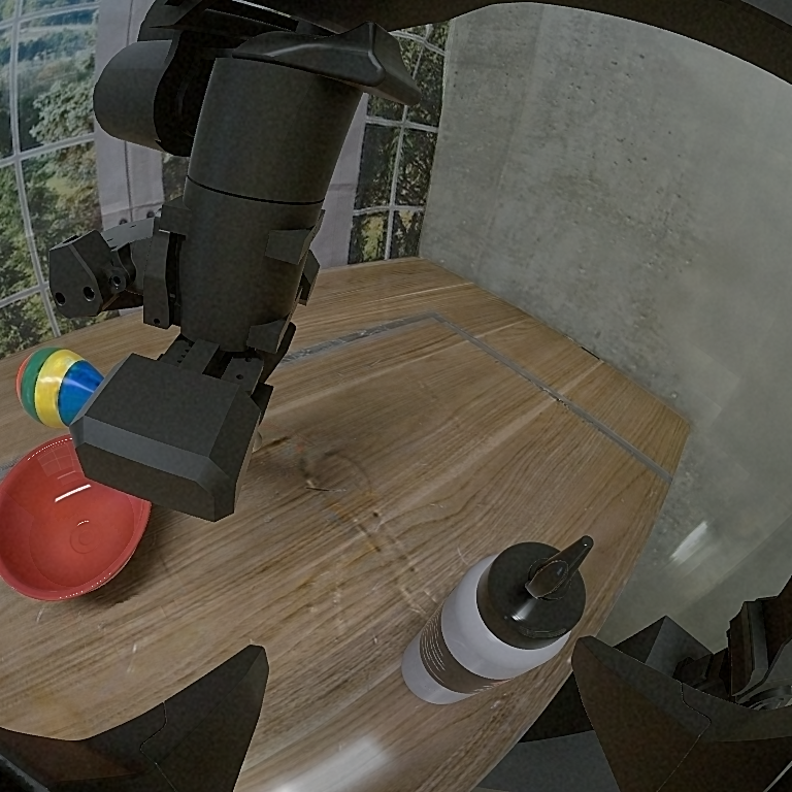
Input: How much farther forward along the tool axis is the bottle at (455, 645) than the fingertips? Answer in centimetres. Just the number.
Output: 6.3
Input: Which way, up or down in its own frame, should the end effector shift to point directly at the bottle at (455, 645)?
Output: down
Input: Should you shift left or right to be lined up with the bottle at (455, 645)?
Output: right
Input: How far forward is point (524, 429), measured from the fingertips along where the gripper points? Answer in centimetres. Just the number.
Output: 39.5
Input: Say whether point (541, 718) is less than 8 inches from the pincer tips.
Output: no
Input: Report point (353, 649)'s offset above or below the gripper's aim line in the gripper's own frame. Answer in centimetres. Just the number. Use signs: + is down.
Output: 12.8
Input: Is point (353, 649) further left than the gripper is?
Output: yes
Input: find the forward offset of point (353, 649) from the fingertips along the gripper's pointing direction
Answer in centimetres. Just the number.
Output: 14.7
